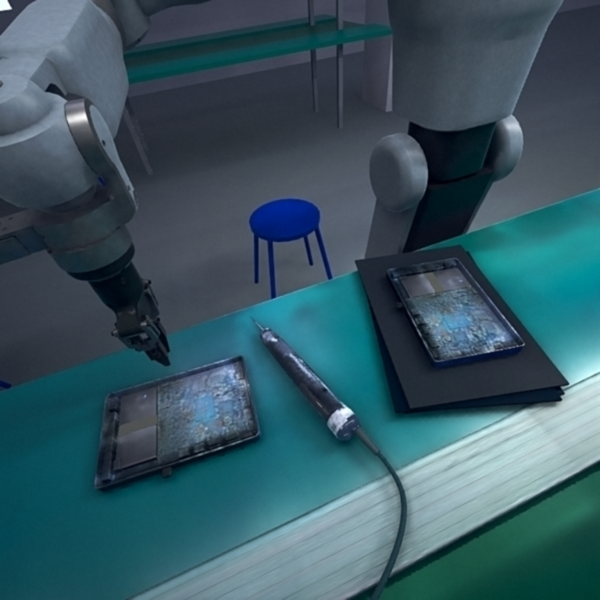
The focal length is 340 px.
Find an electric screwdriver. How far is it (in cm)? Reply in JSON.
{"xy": [344, 421], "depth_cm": 43.0}
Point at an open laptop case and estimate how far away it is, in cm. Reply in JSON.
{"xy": [137, 444], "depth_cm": 46.1}
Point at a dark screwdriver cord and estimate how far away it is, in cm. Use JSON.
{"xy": [386, 572], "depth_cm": 32.5}
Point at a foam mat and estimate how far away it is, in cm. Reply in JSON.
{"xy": [513, 373], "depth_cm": 47.6}
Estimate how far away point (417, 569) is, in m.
0.371
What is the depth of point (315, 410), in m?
0.484
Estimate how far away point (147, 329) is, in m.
0.395
